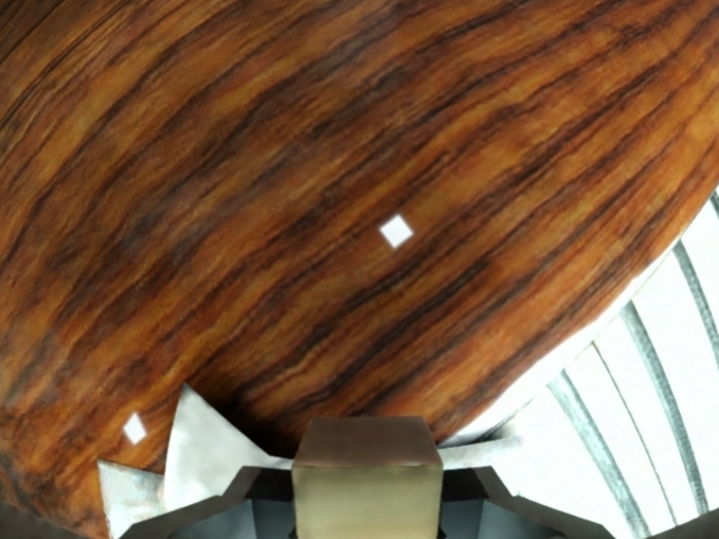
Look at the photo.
> Is distance camera to point 338,230 smaller than 0.06 m? (Y/N)
N
> In this picture, how far from the camera is the small wooden block at 352,477? (in metres)
0.066 m
> From this vantage point, how far off is point 173,322? (in metres)
0.121 m
> Distance of point 306,28 from the lens? (in metres)
0.122 m
> Depth reading at point 32,36? (in metres)
0.121 m
> Find the distance between point 716,290 and the camera. (in metres)
0.122 m
> Let me check the distance from the small wooden block at 352,477 to point 716,290. (in metres)
0.178 m
